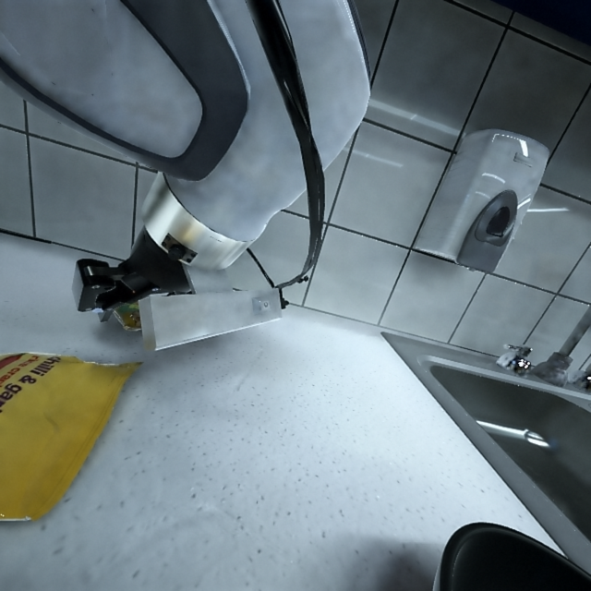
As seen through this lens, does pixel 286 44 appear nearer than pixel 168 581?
Yes

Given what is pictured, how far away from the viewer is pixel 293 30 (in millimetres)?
91

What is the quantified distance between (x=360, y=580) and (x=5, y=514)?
190 mm

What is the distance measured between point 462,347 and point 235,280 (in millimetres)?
621

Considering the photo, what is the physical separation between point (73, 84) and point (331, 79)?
0.104 metres

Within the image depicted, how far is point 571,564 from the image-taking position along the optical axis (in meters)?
0.110

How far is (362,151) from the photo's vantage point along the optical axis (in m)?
0.442

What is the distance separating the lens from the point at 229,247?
17.7 cm

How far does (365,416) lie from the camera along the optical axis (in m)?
0.255

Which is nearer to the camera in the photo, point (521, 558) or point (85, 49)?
point (85, 49)

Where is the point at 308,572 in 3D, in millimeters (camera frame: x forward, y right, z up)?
(126, 8, -158)

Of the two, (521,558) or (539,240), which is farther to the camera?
(539,240)

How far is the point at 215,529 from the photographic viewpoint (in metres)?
0.132

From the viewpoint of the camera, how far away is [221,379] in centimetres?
24.6

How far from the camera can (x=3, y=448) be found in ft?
0.392

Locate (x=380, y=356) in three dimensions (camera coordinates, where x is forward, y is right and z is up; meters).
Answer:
(0.409, 0.159, -0.114)

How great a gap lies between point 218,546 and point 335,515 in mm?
79

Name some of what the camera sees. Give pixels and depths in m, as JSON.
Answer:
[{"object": "dispenser", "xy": [472, 254], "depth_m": 0.401}, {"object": "faucet spout", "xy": [583, 324], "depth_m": 0.488}]
